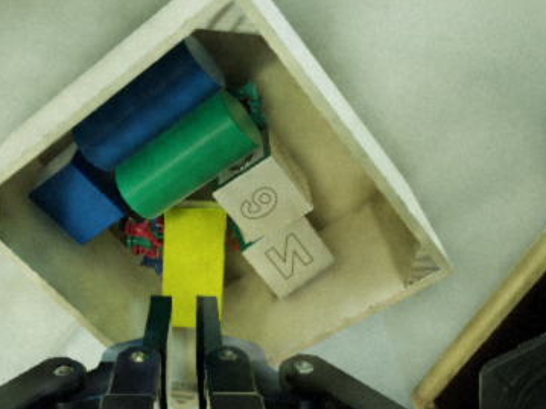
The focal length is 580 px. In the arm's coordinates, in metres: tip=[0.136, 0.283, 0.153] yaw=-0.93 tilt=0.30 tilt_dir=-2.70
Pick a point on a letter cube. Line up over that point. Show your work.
Letter cube: at (283, 269)
Spot straight below the gripper: (196, 213)
Gap right in the image ≈ 0.039 m
Gap up in the image ≈ -0.015 m
Image right, in the arm's axes = (cos(yaw), sin(yaw)) = (cos(-0.93), sin(-0.93)) = (0.598, -0.802)
Image up, in the arm's axes = (-sin(yaw), cos(yaw)) = (0.802, 0.598)
Move = gap right × image right + gap up × image up = 0.039 × (0.598, -0.802) + (-0.015) × (0.802, 0.598) = (0.011, -0.040) m
Target = tip + move = (0.136, 0.283) + (0.011, -0.040) = (0.147, 0.243) m
Distance to move = √(0.011² + (-0.040)²) = 0.041 m
Already lined up (within 0.02 m)? 0.041 ≥ 0.02, so no
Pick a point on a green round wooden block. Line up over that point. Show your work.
Green round wooden block: at (215, 139)
Spot straight below the gripper: (196, 213)
Gap right in the image ≈ 0.008 m
Gap up in the image ≈ 0.046 m
Image right, in the arm's axes = (cos(yaw), sin(yaw)) = (cos(-0.93), sin(-0.93)) = (0.598, -0.802)
Image up, in the arm's axes = (-sin(yaw), cos(yaw)) = (0.802, 0.598)
Move = gap right × image right + gap up × image up = 0.008 × (0.598, -0.802) + 0.046 × (0.802, 0.598) = (0.042, 0.021) m
Target = tip + move = (0.136, 0.283) + (0.042, 0.021) = (0.178, 0.304) m
Distance to move = √(0.042² + 0.021²) = 0.047 m
Already lined up (within 0.02 m)? 0.047 ≥ 0.02, so no
